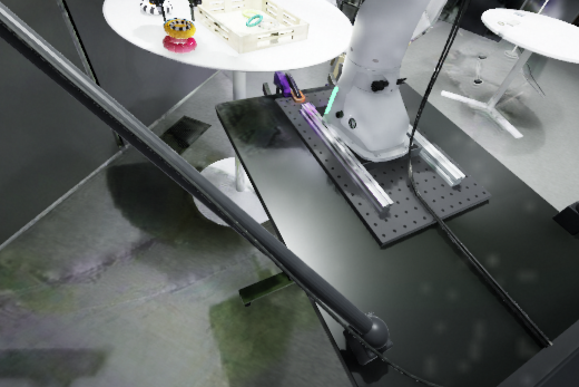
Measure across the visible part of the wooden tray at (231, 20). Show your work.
Real size ≈ 35.3 cm
Edge pixels: (203, 25), (309, 25)
Size in the image = 309 − 203 = 106 px
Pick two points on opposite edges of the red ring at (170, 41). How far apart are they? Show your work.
Real size ≈ 9.3 cm
Edge pixels: (162, 44), (196, 45)
Size in the image = √((196 − 162)² + (45 − 44)²) = 34 px
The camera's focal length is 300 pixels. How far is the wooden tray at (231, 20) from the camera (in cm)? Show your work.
Distance from the camera = focal length × real size ÷ size in the image = 300 × 35.3 ÷ 106 = 99.9 cm
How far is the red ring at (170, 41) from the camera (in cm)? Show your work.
Distance from the camera = focal length × real size ÷ size in the image = 300 × 9.3 ÷ 34 = 82.1 cm
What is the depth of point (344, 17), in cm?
124.6
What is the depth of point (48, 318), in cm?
134.0
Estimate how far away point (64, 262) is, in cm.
150.8
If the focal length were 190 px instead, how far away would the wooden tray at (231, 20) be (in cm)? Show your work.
Distance from the camera = focal length × real size ÷ size in the image = 190 × 35.3 ÷ 106 = 63.3 cm
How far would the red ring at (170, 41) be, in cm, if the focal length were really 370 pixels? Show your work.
Distance from the camera = focal length × real size ÷ size in the image = 370 × 9.3 ÷ 34 = 101.2 cm
